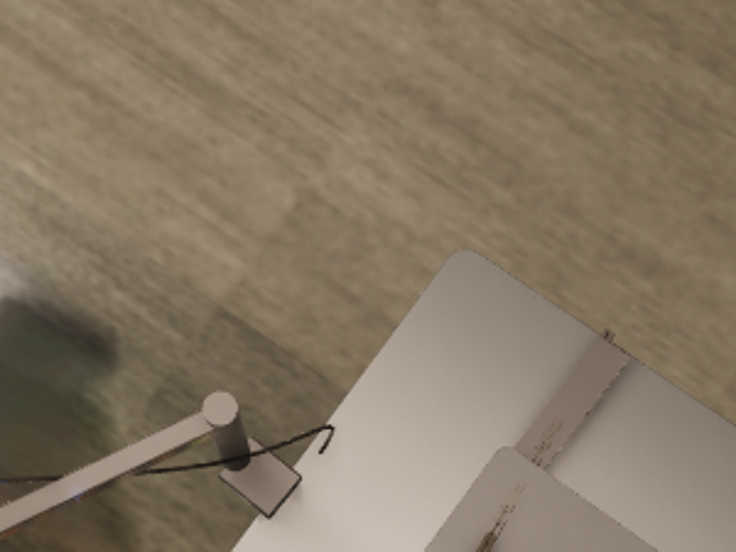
The point at (396, 239) sits deeper in the scene than the point at (283, 523), by 0.94 meters.
From the viewpoint of this photo, the point at (371, 347) is 3.04 meters away.
The range from the camera to the point at (629, 460) is 2.15 meters.
The point at (11, 202) lies at roughly 3.10 meters from the camera.
Measured in 3D, the distance from the point at (629, 460) to the point at (283, 523) is 0.33 meters.
The distance between the lens and the point at (69, 418) is 3.02 meters.
Relative to the camera, the point at (545, 290) sits at a depth of 3.06 meters.
